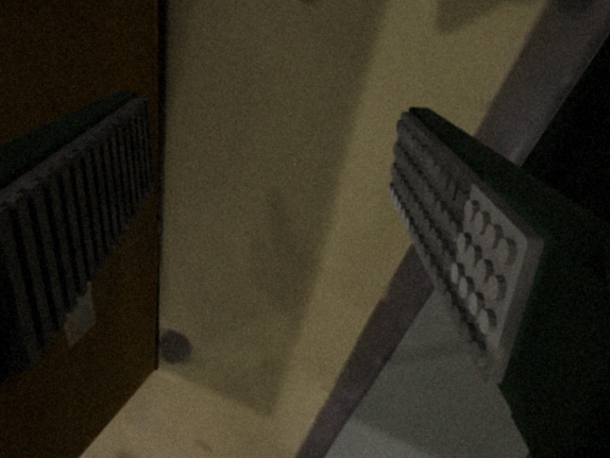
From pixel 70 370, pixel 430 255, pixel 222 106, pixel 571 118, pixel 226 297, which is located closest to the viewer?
pixel 430 255

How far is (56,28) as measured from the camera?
0.201m

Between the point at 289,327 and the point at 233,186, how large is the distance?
0.381 ft

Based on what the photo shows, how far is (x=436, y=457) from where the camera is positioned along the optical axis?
5.794 feet

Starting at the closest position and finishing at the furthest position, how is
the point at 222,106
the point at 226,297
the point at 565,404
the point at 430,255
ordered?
the point at 565,404 → the point at 430,255 → the point at 222,106 → the point at 226,297

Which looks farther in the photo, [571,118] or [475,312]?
[571,118]

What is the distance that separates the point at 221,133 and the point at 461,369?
1411 millimetres

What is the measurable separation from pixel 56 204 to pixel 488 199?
58 mm

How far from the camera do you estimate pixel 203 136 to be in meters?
0.297

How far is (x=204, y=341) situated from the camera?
1.335 feet

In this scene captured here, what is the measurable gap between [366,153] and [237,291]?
0.507 ft

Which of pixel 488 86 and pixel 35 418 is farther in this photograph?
pixel 35 418

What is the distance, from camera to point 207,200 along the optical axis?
32.3cm

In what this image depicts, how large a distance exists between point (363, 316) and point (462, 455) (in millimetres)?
1644

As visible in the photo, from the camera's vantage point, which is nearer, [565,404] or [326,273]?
[565,404]

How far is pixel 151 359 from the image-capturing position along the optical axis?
0.433m

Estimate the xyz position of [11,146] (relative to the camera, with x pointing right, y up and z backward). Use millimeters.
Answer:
(-43, 12, -71)

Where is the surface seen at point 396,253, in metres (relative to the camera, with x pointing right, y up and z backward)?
(0.054, -0.014, -0.289)

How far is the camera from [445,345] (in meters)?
1.479

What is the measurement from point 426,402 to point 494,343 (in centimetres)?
171.5

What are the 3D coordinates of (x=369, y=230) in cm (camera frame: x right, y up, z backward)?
(3.8, -0.1, -28.7)

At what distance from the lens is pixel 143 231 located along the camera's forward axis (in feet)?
1.079

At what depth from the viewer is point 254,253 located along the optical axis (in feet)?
1.090
